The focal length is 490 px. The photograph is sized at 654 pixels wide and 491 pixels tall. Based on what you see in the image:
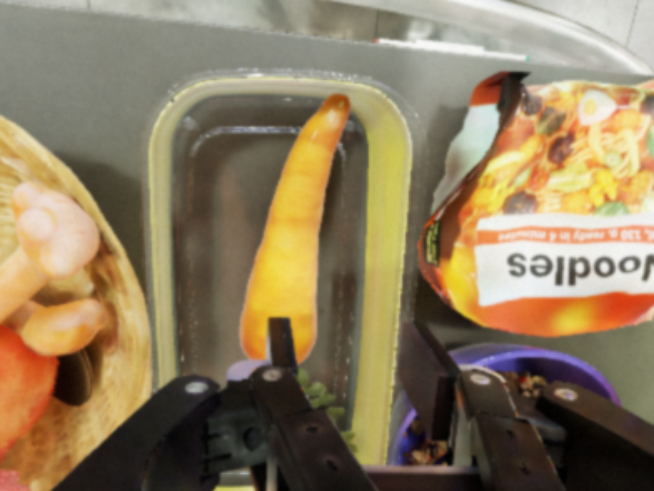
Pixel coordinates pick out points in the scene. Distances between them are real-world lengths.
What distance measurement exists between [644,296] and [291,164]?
19.6cm

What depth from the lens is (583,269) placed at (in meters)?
0.26

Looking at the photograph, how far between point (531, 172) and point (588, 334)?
14.3 centimetres

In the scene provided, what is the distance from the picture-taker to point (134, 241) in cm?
24.8

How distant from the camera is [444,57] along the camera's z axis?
0.26 metres

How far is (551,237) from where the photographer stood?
0.839 ft

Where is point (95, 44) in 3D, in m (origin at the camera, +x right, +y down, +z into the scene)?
(-0.111, -0.096, 0.220)

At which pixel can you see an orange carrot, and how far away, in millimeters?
(277, 283), 231 millimeters

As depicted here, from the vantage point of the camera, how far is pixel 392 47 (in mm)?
252

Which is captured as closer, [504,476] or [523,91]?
[504,476]

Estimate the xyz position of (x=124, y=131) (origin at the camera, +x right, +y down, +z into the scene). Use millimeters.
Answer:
(-103, -58, 233)

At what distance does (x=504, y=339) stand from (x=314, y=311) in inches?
5.30

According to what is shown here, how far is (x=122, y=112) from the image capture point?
0.756 ft

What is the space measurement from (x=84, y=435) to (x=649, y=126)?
0.32m

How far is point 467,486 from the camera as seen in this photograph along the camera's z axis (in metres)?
0.09

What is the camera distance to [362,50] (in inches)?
9.81
